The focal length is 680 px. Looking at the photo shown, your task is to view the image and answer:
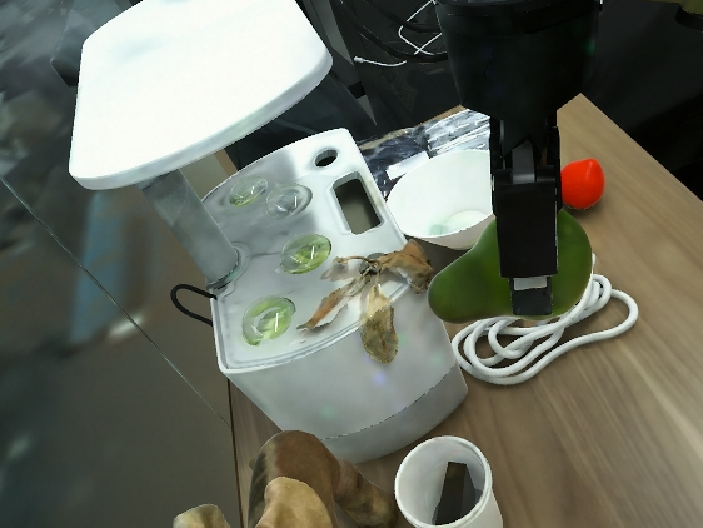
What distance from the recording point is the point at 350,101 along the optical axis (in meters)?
1.369

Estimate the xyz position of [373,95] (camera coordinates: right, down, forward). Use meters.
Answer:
(0.043, -0.332, 1.348)

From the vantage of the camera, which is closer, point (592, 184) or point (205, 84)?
point (205, 84)

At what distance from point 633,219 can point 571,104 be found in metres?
0.204

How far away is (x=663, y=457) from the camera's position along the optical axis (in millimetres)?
450

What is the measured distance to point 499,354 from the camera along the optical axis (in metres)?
0.541

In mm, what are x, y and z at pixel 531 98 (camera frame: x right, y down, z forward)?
(81, -75, 307)

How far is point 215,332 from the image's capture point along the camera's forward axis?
488 millimetres

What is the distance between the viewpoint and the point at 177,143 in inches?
13.45

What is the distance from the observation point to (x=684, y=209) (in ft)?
1.928

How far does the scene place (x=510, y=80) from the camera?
0.306m

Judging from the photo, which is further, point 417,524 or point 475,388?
point 475,388

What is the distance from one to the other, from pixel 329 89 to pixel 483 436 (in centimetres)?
106.7

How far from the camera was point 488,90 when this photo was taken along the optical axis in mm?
315

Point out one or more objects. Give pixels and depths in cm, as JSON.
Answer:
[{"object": "green dome", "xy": [265, 312], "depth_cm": 46.6}, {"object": "round red toy", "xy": [586, 175], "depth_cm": 60.2}, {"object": "white cup", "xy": [427, 463], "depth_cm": 45.8}, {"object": "brown moose plush", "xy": [290, 489], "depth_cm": 35.1}, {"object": "white rope", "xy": [578, 312], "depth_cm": 52.5}, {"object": "white hydroponic planter", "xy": [145, 98], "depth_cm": 39.5}]

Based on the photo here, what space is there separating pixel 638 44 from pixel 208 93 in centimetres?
97.0

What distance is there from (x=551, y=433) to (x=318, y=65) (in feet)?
1.016

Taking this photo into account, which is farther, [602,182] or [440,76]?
[440,76]
